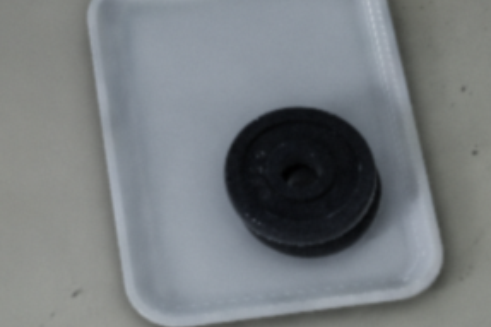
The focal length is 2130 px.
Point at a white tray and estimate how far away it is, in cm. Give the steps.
Pixel: (178, 266)
Opposite edges: (106, 159), (413, 116)
Span in pixels = √((413 - 106)² + (159 - 116)²) = 310 px
Real span ≈ 19.9 cm
Distance = focal length × real span / span in pixels = 2130 × 19.9 / 310 = 136.7 cm
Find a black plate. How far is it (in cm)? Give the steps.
Pixel: (315, 144)
Opposite edges: (224, 175), (376, 175)
Span in pixels = 376 - 224 = 152 px
Real span ≈ 9.5 cm
Distance = focal length × real span / span in pixels = 2130 × 9.5 / 152 = 133.1 cm
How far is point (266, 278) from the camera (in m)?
1.319
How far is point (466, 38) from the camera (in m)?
1.419
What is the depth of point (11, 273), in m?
1.319
